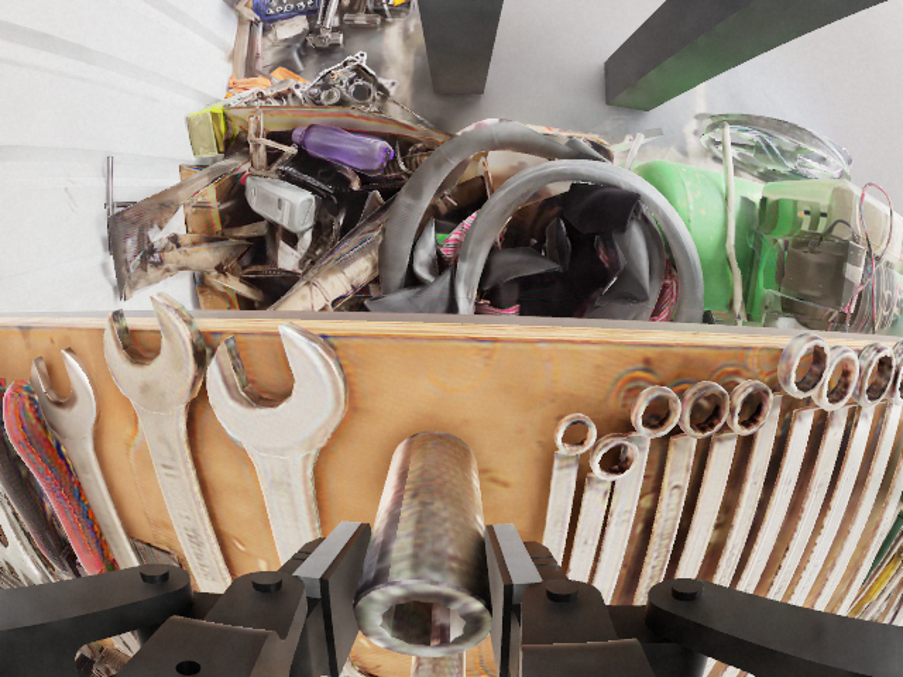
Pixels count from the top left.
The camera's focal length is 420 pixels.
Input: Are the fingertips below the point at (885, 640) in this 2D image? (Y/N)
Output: N.
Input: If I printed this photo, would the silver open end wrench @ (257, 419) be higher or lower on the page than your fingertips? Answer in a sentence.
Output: In the photo, the silver open end wrench @ (257, 419) appears higher than the fingertips.
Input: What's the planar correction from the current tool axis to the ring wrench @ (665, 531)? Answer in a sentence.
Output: In the gripper frame, pointing the fingers straight at the ring wrench @ (665, 531) calls for a shift of 88 mm right and 13 mm down.
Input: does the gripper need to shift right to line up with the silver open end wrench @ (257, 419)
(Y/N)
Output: N.
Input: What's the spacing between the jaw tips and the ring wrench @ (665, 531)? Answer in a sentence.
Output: The fingertips are 101 mm from the ring wrench @ (665, 531).
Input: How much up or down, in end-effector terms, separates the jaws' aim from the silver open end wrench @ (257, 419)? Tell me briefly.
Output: Looks like 33 mm up.
